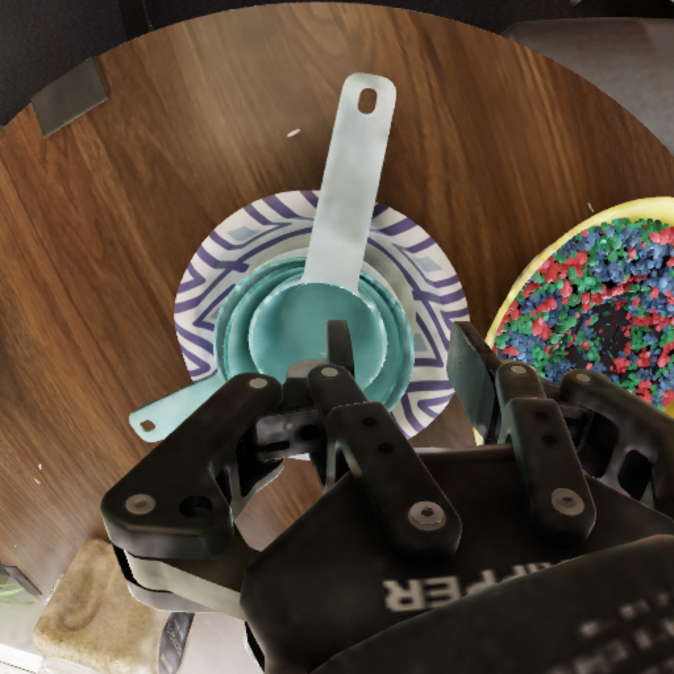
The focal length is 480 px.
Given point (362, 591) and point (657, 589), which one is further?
point (362, 591)

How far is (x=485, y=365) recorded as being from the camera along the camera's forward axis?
0.439 ft

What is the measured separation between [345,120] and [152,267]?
0.494 ft

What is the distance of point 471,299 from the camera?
258 millimetres

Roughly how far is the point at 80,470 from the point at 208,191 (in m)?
0.252

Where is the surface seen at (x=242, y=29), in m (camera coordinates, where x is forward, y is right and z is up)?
(0.203, -0.048, 0.156)

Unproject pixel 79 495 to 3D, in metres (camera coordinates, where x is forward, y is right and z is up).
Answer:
(0.350, -0.217, -0.139)

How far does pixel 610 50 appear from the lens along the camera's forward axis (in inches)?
29.49

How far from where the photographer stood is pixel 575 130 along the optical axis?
0.215 m

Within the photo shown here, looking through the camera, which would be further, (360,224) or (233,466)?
(360,224)

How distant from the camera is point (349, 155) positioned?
0.572 feet

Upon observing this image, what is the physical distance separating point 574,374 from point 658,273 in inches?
5.30

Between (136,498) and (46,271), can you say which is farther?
(46,271)

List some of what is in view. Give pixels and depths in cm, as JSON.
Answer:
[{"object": "teal utensil", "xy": [345, 213], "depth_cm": 18.2}, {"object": "big jar", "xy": [117, 673], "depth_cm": 25.6}]

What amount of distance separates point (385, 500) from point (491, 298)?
204 mm

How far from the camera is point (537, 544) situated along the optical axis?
0.071 m

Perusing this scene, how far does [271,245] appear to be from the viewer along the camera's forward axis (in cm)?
24.2

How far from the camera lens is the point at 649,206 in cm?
16.9
